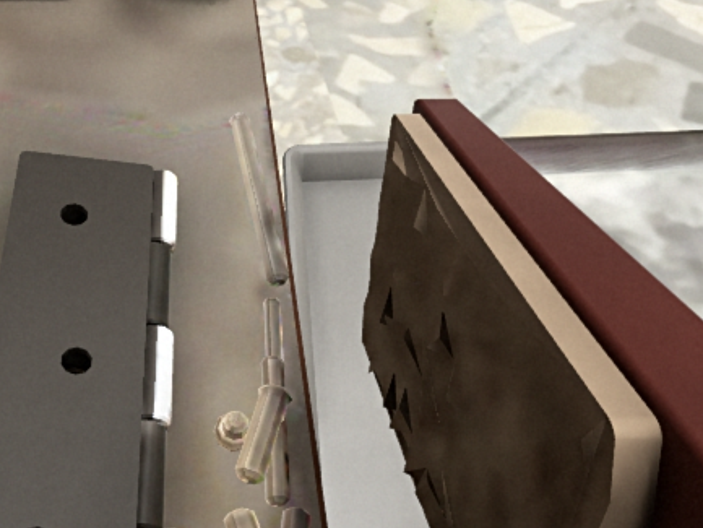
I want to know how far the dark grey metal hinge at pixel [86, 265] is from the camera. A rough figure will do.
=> 9 cm
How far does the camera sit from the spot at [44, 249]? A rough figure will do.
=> 9 cm
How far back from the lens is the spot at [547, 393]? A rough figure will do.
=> 4 cm
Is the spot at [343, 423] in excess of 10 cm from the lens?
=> Yep
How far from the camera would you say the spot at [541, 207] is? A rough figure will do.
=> 5 cm
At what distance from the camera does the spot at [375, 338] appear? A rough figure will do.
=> 7 cm
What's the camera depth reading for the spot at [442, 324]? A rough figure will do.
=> 6 cm
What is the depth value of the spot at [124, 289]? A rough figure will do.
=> 9 cm
